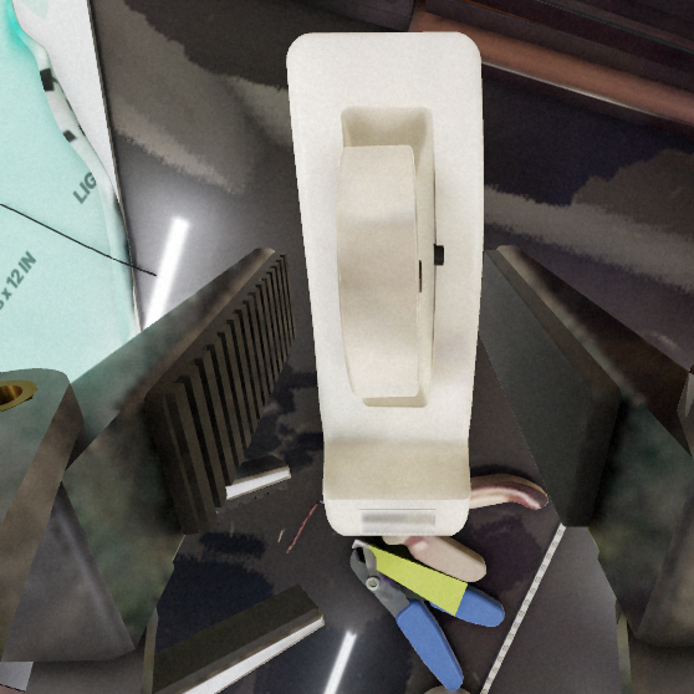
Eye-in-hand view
Q1. Aligning with the white led strip seen at 552,544. Lateral correction? Vertical correction?
A1. right by 100 mm / down by 194 mm

Q2. Could you tell me how far to the left or right the surface at 234,188 is from the fingers?
A2. left by 85 mm

Q3. to point at the surface at 55,67 how must the gripper move in left right and up down
A3. left by 176 mm / up by 62 mm

Q4. What's the approach-axis offset to the white led strip seen at 552,544 from the fingertips?
A4. about 96 mm

Q5. What is the projected distance from the fingertips to the surface at 55,67 along the approach direction?
A5. about 189 mm

Q6. Teleop check: in the wrist view, should I jog up or down to line up with the surface at 234,188, and how far?
A6. up by 4 mm

